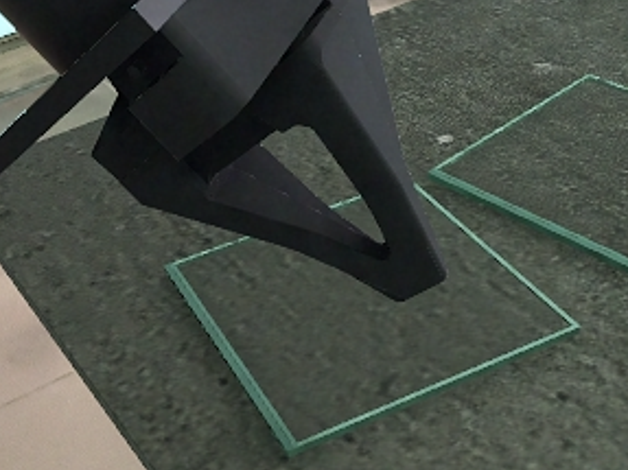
Operator: i need the depth for the spot at pixel (x=68, y=29)
Robot: I'd say 21.6 centimetres.
Operator: what is distance of the spot at pixel (x=230, y=40) to the camera
Robot: Depth: 19.8 centimetres.
Operator: What distance separates the spot at pixel (x=298, y=53) from the camera?
Robot: It's 21.0 centimetres away.
Operator: Depth order question: does the spot at pixel (x=145, y=92) come after the spot at pixel (x=390, y=228) going away from the camera? (Y/N)
Robot: N
Operator: Could you estimate how far the spot at pixel (x=416, y=243) is from the camera?
Robot: It's 25.2 centimetres away.
Operator: camera to the spot at pixel (x=388, y=226) distance pls
Robot: The depth is 24.9 centimetres.
